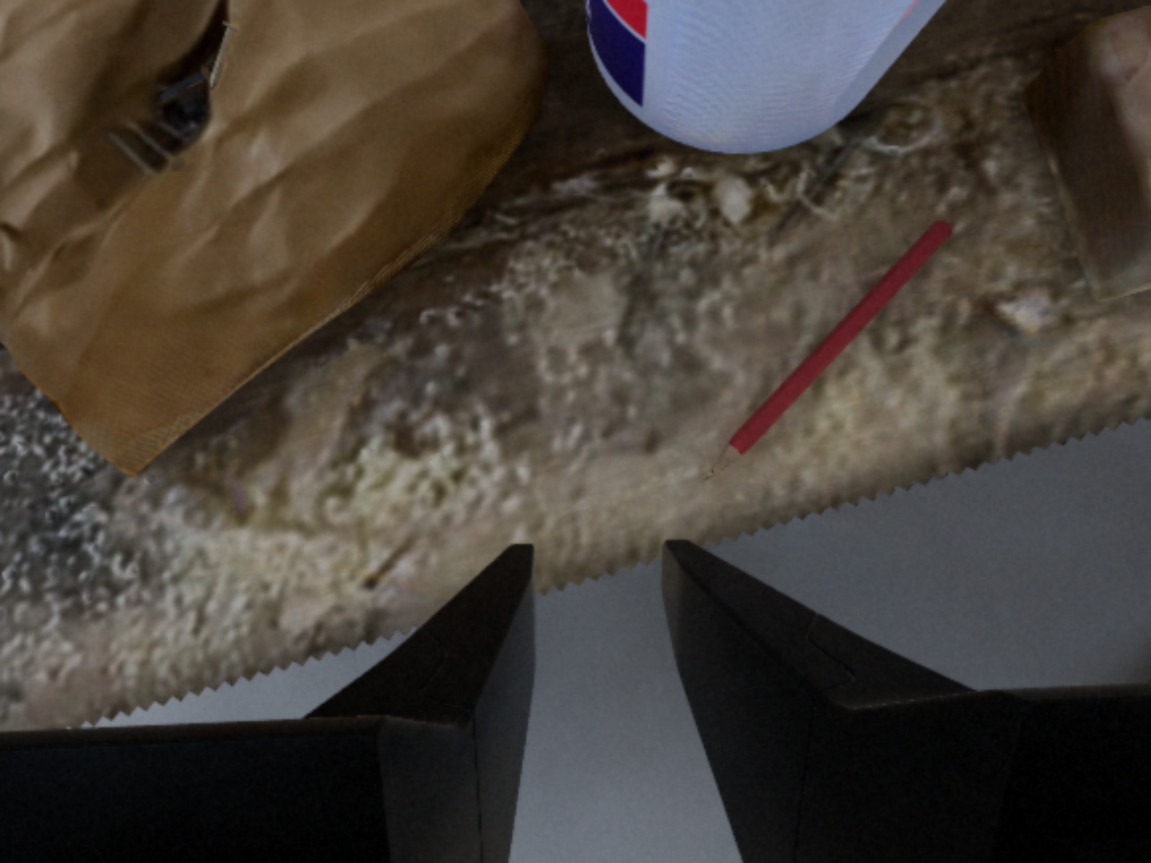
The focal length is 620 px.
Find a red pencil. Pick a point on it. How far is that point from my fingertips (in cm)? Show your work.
Where the fingertips would meet: at (598, 571), depth ≈ 11.1 cm
Red pencil: at (820, 355), depth ≈ 17.7 cm
Ahead = object depth − fingertip depth = 17.7 − 11.1 = 6.6 cm
Right of the fingertips ≈ 6.6 cm
Down from the fingertips ≈ -4.5 cm
Total distance = √(ahead² + right² + down²) = √(6.6² + 6.6² + (-4.5)²) = 10.4 cm
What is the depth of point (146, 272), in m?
0.166
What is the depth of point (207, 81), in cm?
17.4
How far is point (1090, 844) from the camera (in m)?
0.038
